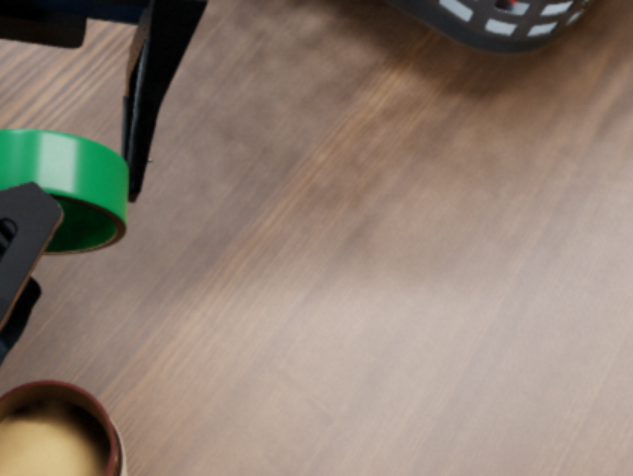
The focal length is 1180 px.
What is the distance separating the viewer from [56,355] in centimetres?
60.3

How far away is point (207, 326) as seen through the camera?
62.0 cm

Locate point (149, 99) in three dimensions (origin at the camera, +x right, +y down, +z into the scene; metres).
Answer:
(-0.063, -0.052, 0.443)

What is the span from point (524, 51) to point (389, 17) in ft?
0.290

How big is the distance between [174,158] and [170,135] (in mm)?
15

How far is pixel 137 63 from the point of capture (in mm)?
474

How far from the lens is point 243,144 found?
2.196ft

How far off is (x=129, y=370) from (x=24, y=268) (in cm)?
23.7

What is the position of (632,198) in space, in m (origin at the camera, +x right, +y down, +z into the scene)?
(0.185, -0.023, 0.688)

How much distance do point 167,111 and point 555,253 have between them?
9.26 inches

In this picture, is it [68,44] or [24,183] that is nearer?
[24,183]

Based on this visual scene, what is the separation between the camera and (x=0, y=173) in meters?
0.405

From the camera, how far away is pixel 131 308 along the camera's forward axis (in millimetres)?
619

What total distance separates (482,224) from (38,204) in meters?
0.338

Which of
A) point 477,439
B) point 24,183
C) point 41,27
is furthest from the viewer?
point 477,439

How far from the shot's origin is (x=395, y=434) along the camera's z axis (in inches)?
23.95

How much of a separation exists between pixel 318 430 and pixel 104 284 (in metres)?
0.136

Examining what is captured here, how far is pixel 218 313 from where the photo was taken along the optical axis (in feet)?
2.047

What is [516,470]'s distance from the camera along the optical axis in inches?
23.97

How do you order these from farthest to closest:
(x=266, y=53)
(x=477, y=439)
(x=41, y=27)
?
(x=266, y=53) > (x=477, y=439) > (x=41, y=27)

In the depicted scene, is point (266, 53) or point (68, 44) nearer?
point (68, 44)

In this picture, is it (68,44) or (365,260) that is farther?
(365,260)

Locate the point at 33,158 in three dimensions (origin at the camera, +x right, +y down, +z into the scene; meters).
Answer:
(-0.098, -0.028, 0.407)
